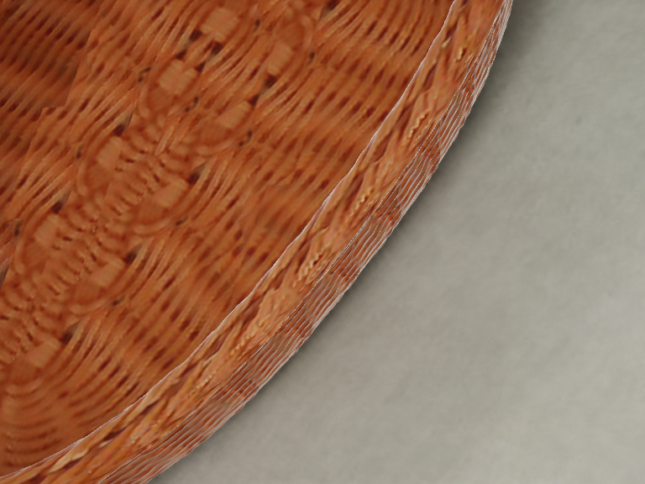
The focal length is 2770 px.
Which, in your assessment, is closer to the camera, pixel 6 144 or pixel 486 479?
pixel 486 479

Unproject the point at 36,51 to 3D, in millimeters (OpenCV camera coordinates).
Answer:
(-101, -67, 984)

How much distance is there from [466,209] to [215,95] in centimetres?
10.6

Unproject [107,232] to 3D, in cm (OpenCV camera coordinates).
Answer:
(-7.2, -0.3, 93.7)

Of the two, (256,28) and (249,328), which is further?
(256,28)

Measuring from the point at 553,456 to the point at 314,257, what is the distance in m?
0.096

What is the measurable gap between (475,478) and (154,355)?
12.3 centimetres

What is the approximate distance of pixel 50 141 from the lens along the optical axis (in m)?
0.963

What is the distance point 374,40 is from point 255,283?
93mm

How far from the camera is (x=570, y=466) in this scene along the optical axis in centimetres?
83.7

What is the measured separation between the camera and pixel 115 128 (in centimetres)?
95.5

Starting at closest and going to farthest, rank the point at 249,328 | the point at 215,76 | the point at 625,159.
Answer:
the point at 249,328 → the point at 625,159 → the point at 215,76

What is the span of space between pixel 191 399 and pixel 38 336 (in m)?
0.123

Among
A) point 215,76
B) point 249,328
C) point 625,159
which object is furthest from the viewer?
point 215,76

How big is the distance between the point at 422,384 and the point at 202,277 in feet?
0.294

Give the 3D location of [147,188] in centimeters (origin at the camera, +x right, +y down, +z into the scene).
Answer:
(-5.9, -1.8, 93.8)

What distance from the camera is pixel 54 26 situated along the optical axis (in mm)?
986

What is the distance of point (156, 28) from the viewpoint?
968 mm

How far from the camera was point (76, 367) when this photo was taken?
917mm

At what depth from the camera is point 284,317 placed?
82.3 centimetres

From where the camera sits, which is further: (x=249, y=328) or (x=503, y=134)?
(x=503, y=134)

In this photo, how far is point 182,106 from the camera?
948 millimetres

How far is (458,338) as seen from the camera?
87.2 centimetres
